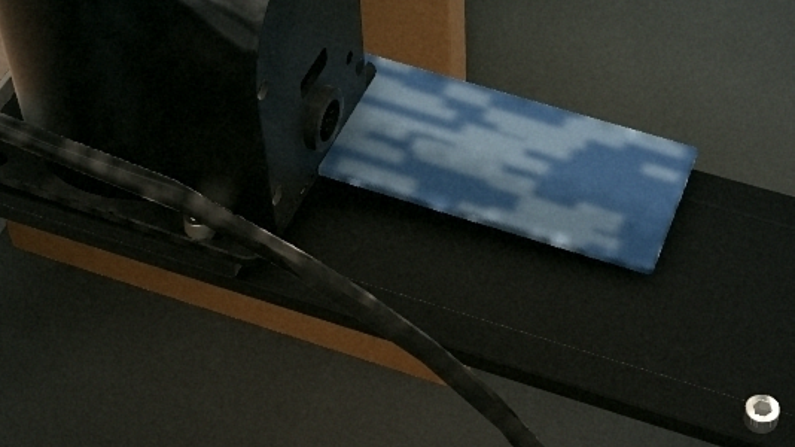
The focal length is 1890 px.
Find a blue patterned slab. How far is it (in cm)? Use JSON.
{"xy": [627, 176], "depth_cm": 51.9}
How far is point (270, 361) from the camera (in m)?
1.403
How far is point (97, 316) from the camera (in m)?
1.441
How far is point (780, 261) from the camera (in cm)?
50.4
